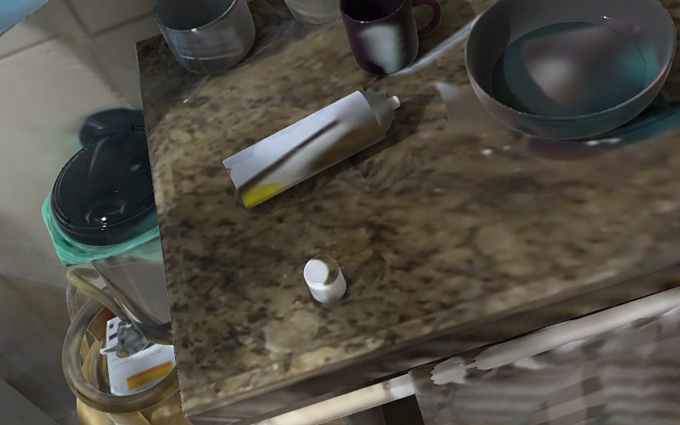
Please tell me the depth of the surface at [96, 164] as seen from the camera. [centimeters] No need to be exact. Digits only.
Answer:
120
Need the farther of the clear jar near [197, 14] and the small white cap near [327, 282] from the camera.
Answer:
clear jar
how far away is the dark bowl near [613, 52] from the camera in this shot
[centimeters] No need to be exact. Digits only.
Answer:
96
Who is nearer to the camera, the surface at [266, 150] or the surface at [224, 10]?
Answer:
surface at [266, 150]
Is the white spray can near [279, 156] or is the surface at [123, 231] the farther one from the camera?
Answer:
surface at [123, 231]
For the surface at [494, 8] and the surface at [319, 279], which is farther from the camera?
Answer:
surface at [494, 8]
Tell me the distance from the camera to the maroon mug near [393, 29]. [centimeters] No need to be exact. Digits only.
Answer:
96
